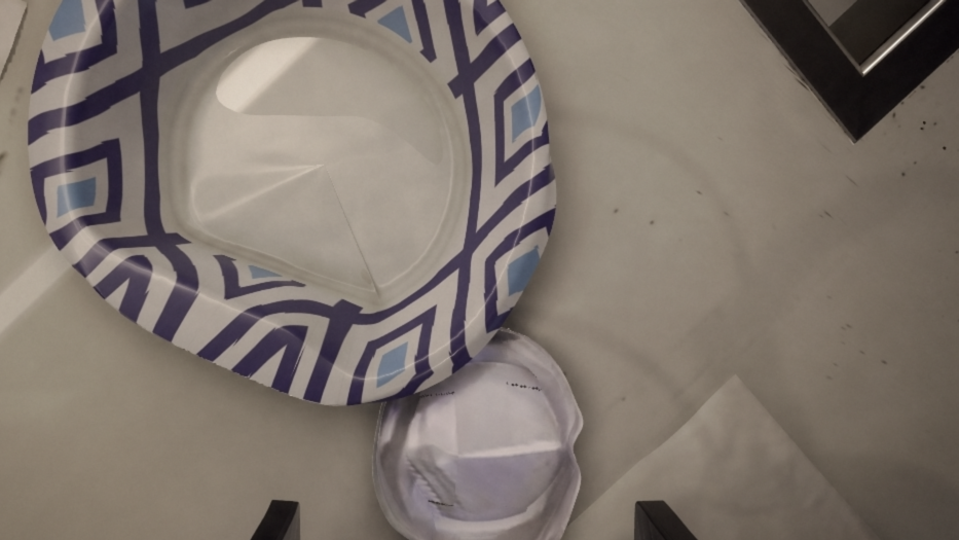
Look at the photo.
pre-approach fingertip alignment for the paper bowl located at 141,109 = left: 9.9cm, up: 11.5cm
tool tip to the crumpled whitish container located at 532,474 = 5.6cm
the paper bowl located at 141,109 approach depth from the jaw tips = 3.9cm
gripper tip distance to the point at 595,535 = 8.9cm
